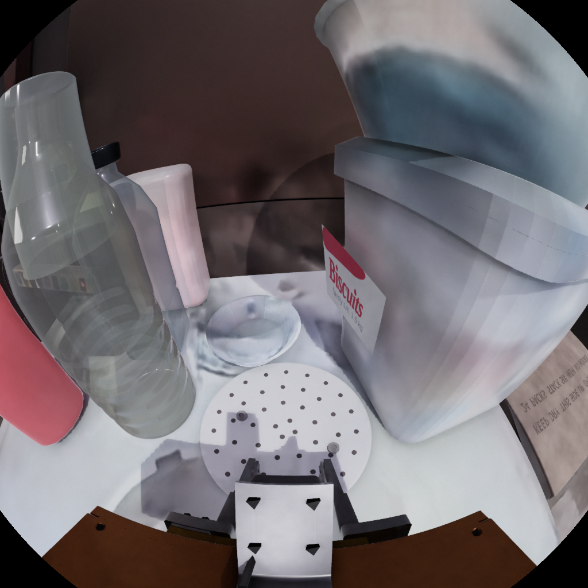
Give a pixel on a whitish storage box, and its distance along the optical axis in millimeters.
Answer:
[400, 270], 158 millimeters

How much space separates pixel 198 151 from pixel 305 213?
202 millimetres

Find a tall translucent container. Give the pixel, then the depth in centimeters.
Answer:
[48, 163], 7.2 centimeters

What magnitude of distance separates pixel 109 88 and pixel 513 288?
521 mm

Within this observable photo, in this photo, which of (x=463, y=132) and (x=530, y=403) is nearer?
(x=463, y=132)

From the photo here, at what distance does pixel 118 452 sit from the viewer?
179 mm

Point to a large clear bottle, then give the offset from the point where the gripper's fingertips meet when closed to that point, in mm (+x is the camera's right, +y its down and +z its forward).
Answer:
[119, 356], offset (-113, -69, 4)

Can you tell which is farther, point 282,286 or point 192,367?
point 282,286

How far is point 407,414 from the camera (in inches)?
6.98

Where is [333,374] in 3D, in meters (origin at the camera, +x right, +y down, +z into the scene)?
(0.045, 0.092, 0.274)

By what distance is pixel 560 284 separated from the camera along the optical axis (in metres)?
0.08

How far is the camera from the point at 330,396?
24.7 cm

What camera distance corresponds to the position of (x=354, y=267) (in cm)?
19.3

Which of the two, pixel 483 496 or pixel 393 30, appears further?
pixel 483 496

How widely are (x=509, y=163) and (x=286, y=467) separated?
10.45 inches

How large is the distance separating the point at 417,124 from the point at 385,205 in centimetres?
6.2

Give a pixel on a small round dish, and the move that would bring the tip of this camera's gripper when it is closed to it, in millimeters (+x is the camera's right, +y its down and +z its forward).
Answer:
(254, 341), offset (-47, -50, 178)

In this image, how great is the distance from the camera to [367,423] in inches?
8.63

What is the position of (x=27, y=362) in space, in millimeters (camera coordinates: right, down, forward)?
(-250, 64, 133)

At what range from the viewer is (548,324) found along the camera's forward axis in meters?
0.10

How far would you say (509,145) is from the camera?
0.233 feet
